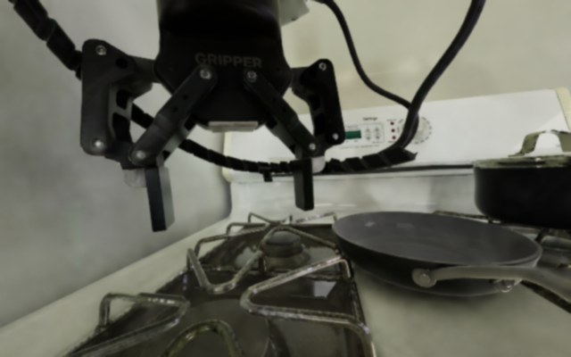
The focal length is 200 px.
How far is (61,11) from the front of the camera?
23.2 centimetres

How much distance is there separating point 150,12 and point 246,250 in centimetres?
45.9

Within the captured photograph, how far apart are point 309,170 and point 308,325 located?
0.516 ft

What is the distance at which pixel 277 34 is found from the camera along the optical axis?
0.125 meters

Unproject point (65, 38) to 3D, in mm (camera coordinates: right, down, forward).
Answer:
(-119, -75, 109)

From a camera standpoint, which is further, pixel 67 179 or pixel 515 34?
pixel 515 34

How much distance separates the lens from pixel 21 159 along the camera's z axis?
197 mm

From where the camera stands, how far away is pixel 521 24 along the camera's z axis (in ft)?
1.963

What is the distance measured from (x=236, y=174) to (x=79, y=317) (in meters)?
0.374

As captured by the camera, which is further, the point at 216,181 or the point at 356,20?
the point at 356,20

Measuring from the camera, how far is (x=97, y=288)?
0.716ft

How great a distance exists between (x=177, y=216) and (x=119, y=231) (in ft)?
0.366

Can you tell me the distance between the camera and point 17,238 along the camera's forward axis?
19.2 cm

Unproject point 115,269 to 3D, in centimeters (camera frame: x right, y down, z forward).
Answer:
(-23.4, 12.5, 27.8)

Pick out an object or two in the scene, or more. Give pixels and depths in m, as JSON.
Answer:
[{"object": "grate", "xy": [117, 346], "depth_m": 0.115}, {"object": "frying pan", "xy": [452, 253], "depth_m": 0.278}, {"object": "saucepan lid", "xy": [516, 160], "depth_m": 0.263}, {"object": "dark saucepan", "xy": [518, 201], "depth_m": 0.269}]

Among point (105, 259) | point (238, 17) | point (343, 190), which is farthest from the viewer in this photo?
point (343, 190)

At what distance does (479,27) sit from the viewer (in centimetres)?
61.7

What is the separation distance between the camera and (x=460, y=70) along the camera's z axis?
0.632 metres
